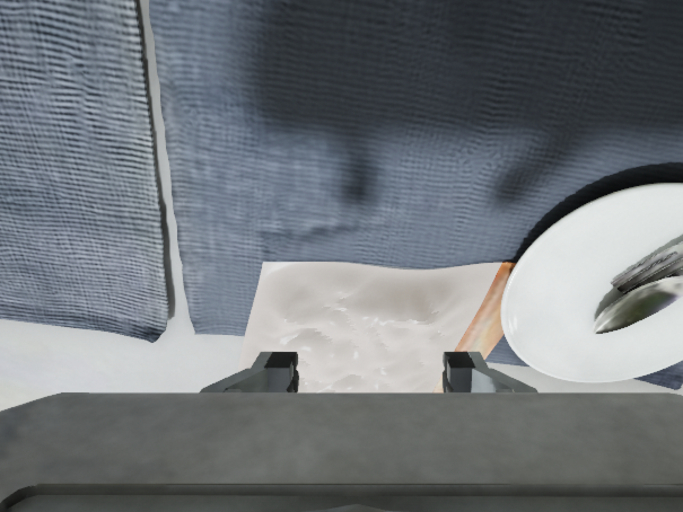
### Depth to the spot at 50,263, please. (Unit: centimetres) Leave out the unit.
25.8

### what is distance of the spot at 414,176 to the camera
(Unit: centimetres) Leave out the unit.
20.9

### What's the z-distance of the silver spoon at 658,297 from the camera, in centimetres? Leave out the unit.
22.5

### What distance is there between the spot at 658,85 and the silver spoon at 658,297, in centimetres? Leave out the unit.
11.7

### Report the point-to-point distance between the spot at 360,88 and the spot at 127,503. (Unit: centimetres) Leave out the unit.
16.7

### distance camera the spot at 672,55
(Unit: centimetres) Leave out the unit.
16.8

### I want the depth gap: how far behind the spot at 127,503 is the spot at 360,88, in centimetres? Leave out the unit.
9.6

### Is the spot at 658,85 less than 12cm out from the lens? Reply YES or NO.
NO

